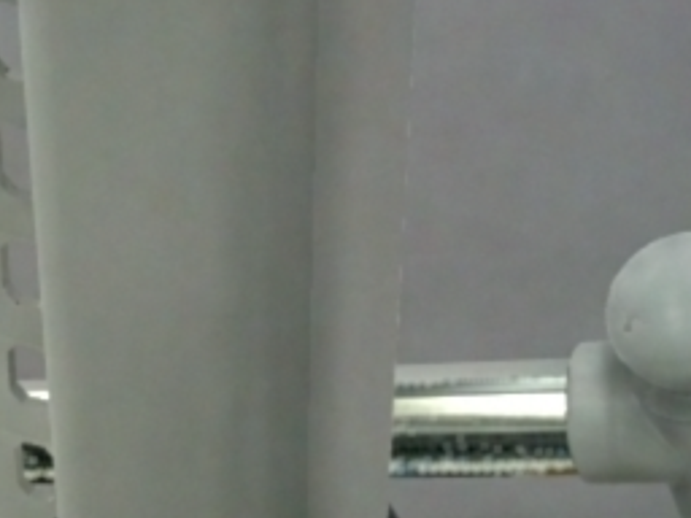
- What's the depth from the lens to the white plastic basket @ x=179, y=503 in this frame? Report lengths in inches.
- About 3.1 in.
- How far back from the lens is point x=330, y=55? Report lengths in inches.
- About 2.6 in from the camera.
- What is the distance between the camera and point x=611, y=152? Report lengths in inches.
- About 30.4 in from the camera.
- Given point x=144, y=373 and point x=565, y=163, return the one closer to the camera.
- Point x=144, y=373 is the nearer one.
